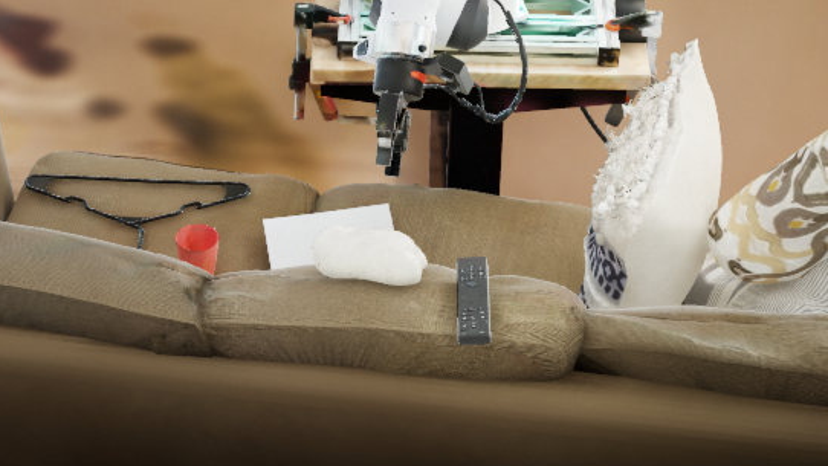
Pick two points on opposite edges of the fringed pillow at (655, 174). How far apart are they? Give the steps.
True size ≈ 19.6 cm
Edges: (602, 167), (720, 184)
Size in the image = √((720 − 602)² + (184 − 167)²) = 119 px
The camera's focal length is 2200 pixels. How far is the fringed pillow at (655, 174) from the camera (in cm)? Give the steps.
Distance = focal length × true size / size in the image = 2200 × 19.6 / 119 = 362.4 cm
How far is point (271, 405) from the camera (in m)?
3.221
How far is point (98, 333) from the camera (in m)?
3.239
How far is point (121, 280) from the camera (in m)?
3.201
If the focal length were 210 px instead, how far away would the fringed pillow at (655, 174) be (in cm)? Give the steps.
Distance = focal length × true size / size in the image = 210 × 19.6 / 119 = 34.6 cm
